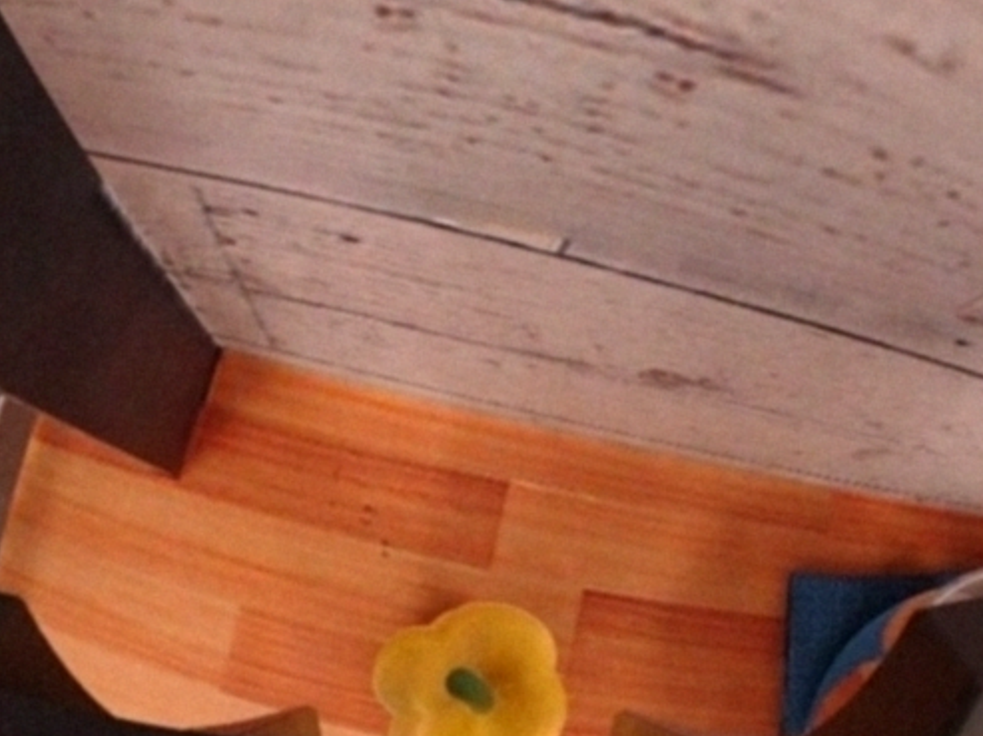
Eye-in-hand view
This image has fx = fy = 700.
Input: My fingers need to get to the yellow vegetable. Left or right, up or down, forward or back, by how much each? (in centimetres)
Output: About 0.4 cm to the left, 0.1 cm up and 0.7 cm forward.
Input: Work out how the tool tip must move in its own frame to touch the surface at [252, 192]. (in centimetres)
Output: The fingertips will meet the surface at [252, 192] after a gripper-frame move of 3.8 cm to the left, 11.6 cm up and 1.6 cm forward.
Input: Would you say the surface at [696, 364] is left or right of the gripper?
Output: Should be right.
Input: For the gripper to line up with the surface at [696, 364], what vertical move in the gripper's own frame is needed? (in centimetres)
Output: It's 7.6 cm up.
